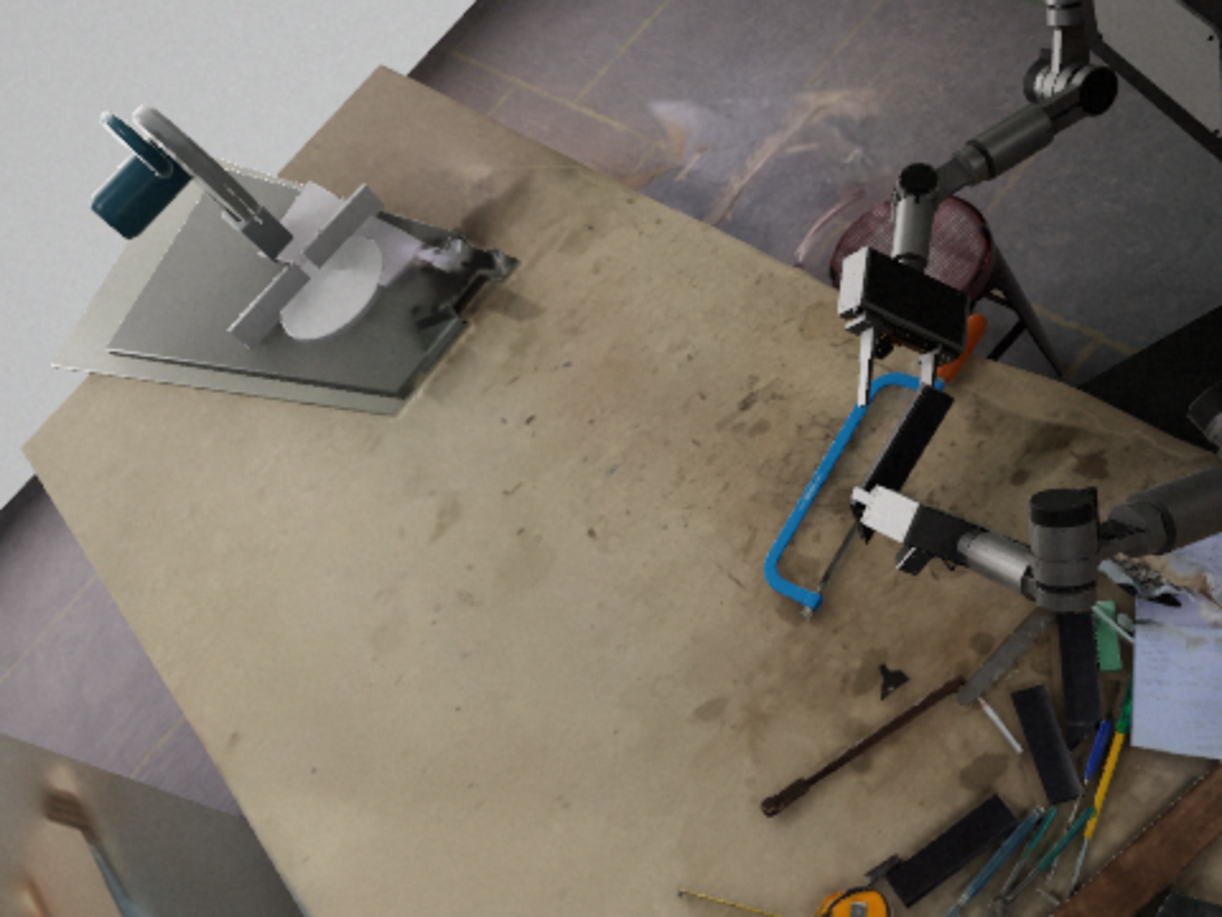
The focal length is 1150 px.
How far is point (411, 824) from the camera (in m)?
1.64
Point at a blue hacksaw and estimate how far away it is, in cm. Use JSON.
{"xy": [821, 475], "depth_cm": 160.3}
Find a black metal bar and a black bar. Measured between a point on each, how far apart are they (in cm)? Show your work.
Black metal bar: pixel (894, 464), depth: about 129.3 cm
Black bar: pixel (930, 874), depth: about 128.0 cm
Offset across the image: about 45.9 cm
Depth offset = 129.3 - 128.0 = 1.3 cm
Straight-line distance = sqrt(offset across the image^2 + depth offset^2) = sqrt(45.9^2 + 1.3^2) = 45.9 cm
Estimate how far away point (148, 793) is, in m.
2.53
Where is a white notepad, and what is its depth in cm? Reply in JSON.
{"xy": [1190, 701], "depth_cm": 124.1}
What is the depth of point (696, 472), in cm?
171.4
